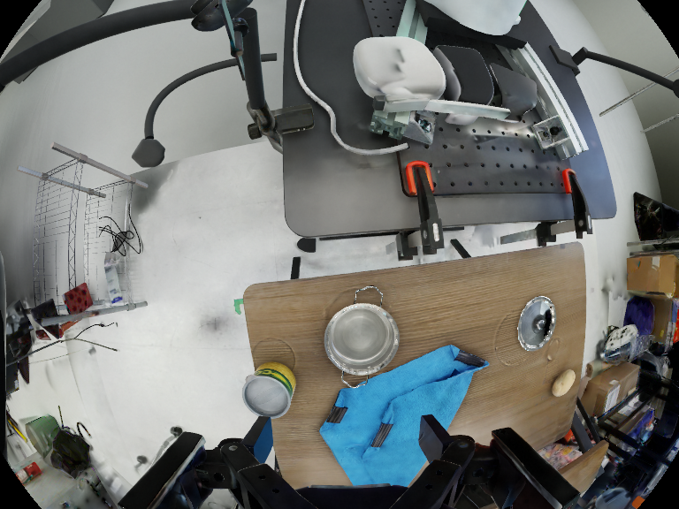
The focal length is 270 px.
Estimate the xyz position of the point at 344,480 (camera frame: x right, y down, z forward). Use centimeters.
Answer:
(0.9, 39.5, 35.7)

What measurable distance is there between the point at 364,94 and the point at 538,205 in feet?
0.958

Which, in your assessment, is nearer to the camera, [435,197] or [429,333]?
[435,197]

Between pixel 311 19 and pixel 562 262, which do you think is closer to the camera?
pixel 311 19

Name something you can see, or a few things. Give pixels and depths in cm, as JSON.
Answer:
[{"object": "silver pot lid", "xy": [536, 325], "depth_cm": 36.8}, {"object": "light brown potato", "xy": [568, 376], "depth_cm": 34.3}]

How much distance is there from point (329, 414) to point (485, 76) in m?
0.518

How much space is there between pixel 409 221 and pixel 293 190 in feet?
0.467

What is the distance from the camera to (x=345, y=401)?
1.191 ft

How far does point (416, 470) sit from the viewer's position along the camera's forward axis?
1.143ft

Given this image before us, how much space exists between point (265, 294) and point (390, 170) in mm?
237

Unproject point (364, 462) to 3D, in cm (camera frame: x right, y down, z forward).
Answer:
(4.2, 34.5, 35.4)

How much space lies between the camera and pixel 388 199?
1.024 ft

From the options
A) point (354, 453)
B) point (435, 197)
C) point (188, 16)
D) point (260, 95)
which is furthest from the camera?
point (354, 453)

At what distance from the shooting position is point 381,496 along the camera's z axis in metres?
0.065

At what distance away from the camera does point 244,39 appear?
15.4 cm

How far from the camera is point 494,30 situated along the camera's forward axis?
0.243 metres

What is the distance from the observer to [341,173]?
31.3cm

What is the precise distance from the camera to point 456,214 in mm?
312
